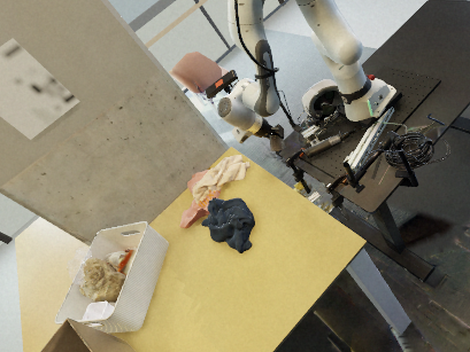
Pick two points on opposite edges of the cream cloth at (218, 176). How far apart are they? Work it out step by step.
True span ~ 26.1 cm
Endpoints: (193, 190), (244, 162)
Apparent span = sqrt((244 - 193)**2 + (190 - 162)**2) = 58 px
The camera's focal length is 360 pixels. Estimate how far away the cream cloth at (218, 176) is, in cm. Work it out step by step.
Depth = focal length * true span / apparent span = 360 * 26.1 / 58 = 162.0 cm
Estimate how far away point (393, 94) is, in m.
1.44
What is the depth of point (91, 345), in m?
1.05
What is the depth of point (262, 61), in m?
1.12
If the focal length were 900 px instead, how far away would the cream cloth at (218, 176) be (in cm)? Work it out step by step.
Depth = focal length * true span / apparent span = 900 * 26.1 / 58 = 405.0 cm
